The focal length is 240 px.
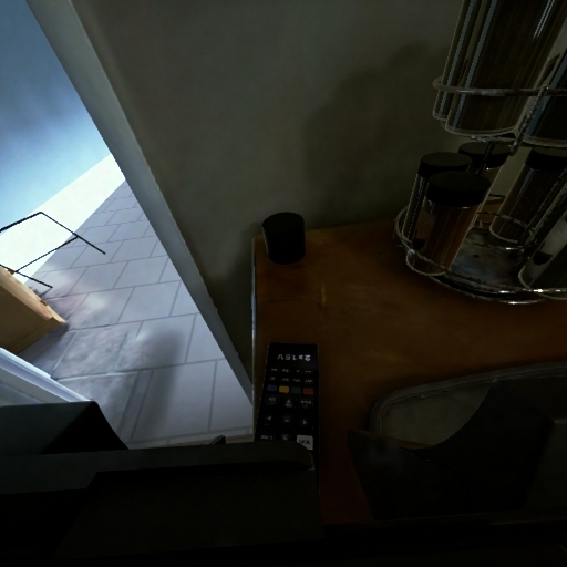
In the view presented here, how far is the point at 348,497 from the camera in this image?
0.495 feet

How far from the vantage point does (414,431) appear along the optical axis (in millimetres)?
161

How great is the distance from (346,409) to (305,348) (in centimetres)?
5.5

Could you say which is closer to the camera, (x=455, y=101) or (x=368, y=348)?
(x=455, y=101)

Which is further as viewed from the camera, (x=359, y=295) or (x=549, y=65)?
(x=359, y=295)

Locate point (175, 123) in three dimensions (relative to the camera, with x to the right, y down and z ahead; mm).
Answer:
(-130, -193, 292)

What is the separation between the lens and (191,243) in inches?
16.16

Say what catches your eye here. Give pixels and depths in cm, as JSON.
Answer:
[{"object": "black cylinder", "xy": [280, 228], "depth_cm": 29.7}, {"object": "seasoning rack", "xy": [488, 255], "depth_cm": 27.3}]

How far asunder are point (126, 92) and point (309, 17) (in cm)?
20.9

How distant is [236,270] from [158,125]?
24.5cm

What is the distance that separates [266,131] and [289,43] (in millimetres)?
83

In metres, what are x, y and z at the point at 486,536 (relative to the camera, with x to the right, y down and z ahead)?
(0.026, 0.033, 0.031)

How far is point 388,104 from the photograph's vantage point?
0.296 m

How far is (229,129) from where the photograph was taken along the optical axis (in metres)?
0.300

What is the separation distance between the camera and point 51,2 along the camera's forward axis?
217mm

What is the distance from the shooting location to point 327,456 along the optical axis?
0.548 feet

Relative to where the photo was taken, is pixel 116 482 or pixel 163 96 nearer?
pixel 116 482

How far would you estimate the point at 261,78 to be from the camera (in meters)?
0.269
